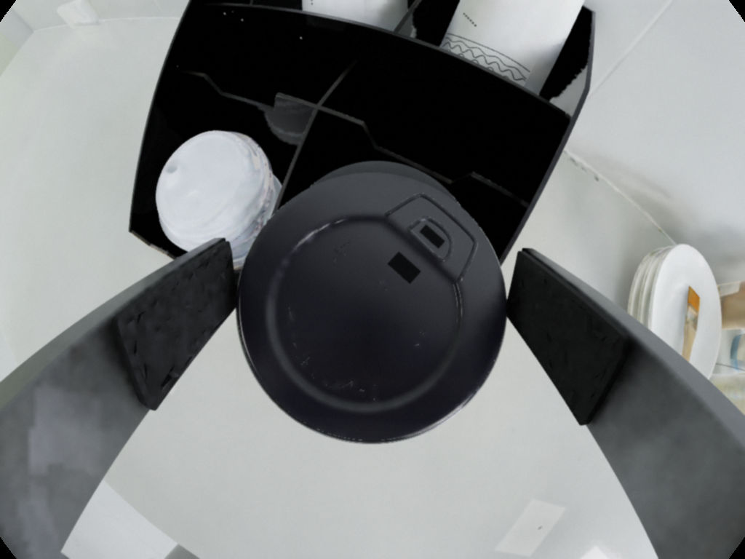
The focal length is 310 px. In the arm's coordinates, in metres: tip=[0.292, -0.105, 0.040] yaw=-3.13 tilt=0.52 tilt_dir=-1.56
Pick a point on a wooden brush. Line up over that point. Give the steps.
Wooden brush: at (690, 315)
Where the gripper would land: (371, 287)
Offset right in the image ~ 0.322 m
Offset up in the image ~ -0.010 m
Image right, in the arm's axes = (cos(yaw), sin(yaw)) = (cos(-3.13), sin(-3.13)) = (-1.000, -0.012)
Image up, in the arm's axes = (-sin(yaw), cos(yaw)) = (0.012, -1.000)
Move = offset right * image right + offset up * image up = 0.322 * (-1.000, -0.012) + (-0.010) * (0.012, -1.000) = (-0.322, 0.006) m
Target = tip + move = (0.292, -0.105) + (-0.322, 0.006) = (-0.030, -0.099) m
Distance to move = sqrt((-0.322)**2 + 0.006**2) = 0.322 m
Already lined up (within 0.02 m)? 0.322 >= 0.02, so no
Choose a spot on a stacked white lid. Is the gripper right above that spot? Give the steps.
Stacked white lid: at (229, 188)
Where the gripper would land: (371, 287)
Offset right in the image ~ -0.091 m
Offset up in the image ~ 0.064 m
Image right, in the arm's axes = (cos(yaw), sin(yaw)) = (cos(-3.13), sin(-3.13)) = (-1.000, -0.012)
Image up, in the arm's axes = (-sin(yaw), cos(yaw)) = (0.012, -1.000)
Move = offset right * image right + offset up * image up = -0.091 * (-1.000, -0.012) + 0.064 * (0.012, -1.000) = (0.092, -0.063) m
Target = tip + move = (0.292, -0.105) + (0.092, -0.063) = (0.384, -0.168) m
Distance to move = sqrt(0.092**2 + (-0.063)**2) = 0.112 m
Lined up (within 0.02 m)? 0.112 >= 0.02, so no
